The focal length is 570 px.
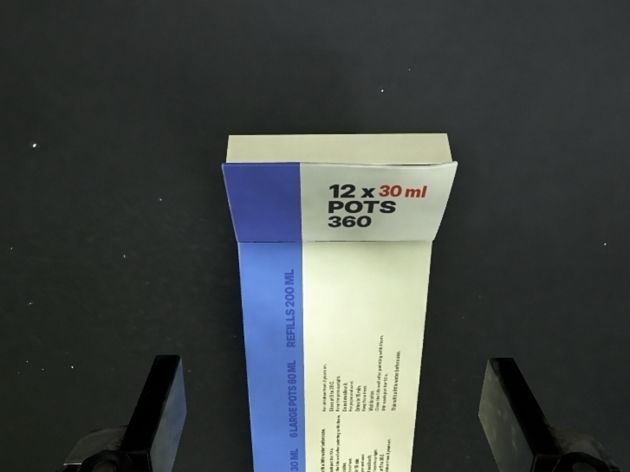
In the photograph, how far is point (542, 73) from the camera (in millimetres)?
225

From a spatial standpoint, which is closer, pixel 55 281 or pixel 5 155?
pixel 5 155

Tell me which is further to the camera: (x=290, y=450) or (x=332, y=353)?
(x=290, y=450)

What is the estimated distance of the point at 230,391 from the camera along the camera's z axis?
294 mm

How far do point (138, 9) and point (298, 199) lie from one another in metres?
0.098

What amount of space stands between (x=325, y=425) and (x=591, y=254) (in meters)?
0.142

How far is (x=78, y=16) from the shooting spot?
0.703 ft

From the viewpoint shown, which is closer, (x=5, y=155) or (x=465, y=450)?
(x=5, y=155)

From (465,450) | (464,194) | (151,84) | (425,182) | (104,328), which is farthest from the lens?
(465,450)

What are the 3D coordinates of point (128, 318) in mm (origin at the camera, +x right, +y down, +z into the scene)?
(-89, 39, 274)

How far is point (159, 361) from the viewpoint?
6.11 inches

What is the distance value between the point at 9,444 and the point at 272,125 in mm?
229

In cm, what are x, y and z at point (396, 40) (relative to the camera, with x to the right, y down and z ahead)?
(3.1, -7.5, 21.9)

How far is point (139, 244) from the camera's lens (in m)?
0.257

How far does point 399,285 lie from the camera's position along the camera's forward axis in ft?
0.720

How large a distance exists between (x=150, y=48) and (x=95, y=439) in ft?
0.484

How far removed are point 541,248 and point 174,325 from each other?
0.174m

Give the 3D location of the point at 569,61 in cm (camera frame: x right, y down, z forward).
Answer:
(9.9, -6.8, 22.4)

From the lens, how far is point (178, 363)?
0.510 feet

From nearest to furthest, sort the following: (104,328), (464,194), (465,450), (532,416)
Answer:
(532,416)
(464,194)
(104,328)
(465,450)

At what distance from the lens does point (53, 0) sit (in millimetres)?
212

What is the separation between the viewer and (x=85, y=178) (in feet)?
0.796

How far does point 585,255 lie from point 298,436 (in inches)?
6.01
